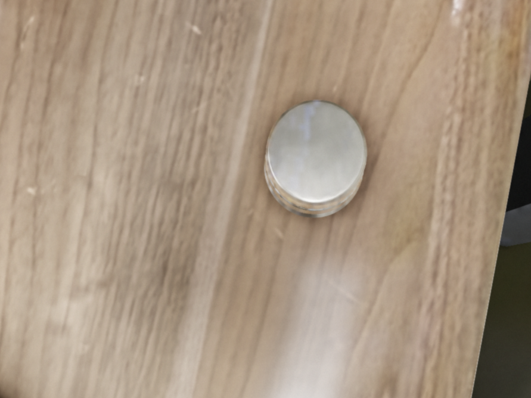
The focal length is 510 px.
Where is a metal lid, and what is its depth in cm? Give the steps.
Position in the image: (320, 147)
Edge pixels: (303, 216), (326, 100)
Span in pixels = √((326 − 303)² + (216 − 100)²) = 118 px
Physical span ≈ 4.4 cm
Distance from the camera = focal length × physical span / span in pixels = 510 × 4.4 / 118 = 19.0 cm
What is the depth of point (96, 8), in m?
0.208
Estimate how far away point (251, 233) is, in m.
0.204
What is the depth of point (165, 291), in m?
0.203
